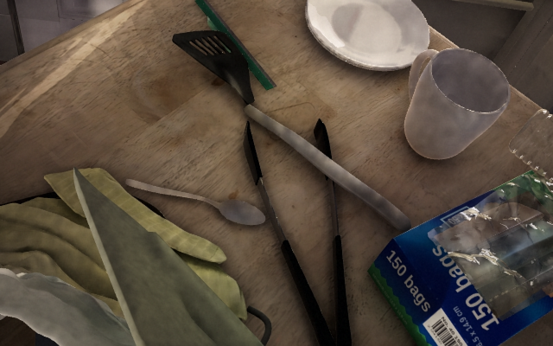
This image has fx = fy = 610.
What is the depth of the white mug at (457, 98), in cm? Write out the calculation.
Actual size ≈ 12.1 cm
Endpoints: (452, 156), (463, 48)
Size in pixels = √((463 - 452)² + (156 - 48)²) = 109 px
Depth = focal length · actual size / size in pixels = 610 · 12.1 / 109 = 67.7 cm
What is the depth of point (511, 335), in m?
0.54
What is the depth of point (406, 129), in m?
0.72
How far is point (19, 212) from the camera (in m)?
0.52
